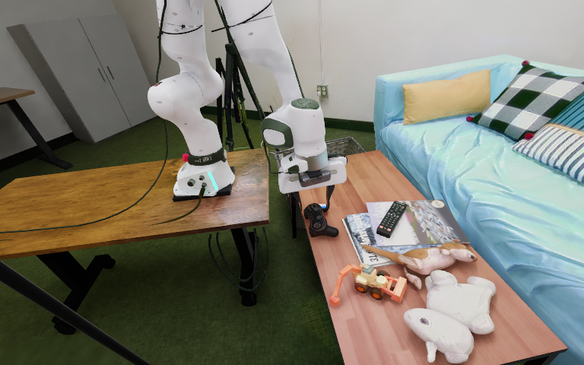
Input: Let me know the depth of the white plush unicorn at (448,332).
Output: 0.515 m
Input: need distance the black gamepad at (312,209) to the toy excavator at (382,276)
Output: 0.321 m
Input: Which of the plain yellow pillow at (426,103) and the toy excavator at (382,276) is at the greater distance from the camera?
Output: the plain yellow pillow
Input: Say whether pixel (534,84) sits closer to the lens than the magazine at (420,214) does.
Output: no
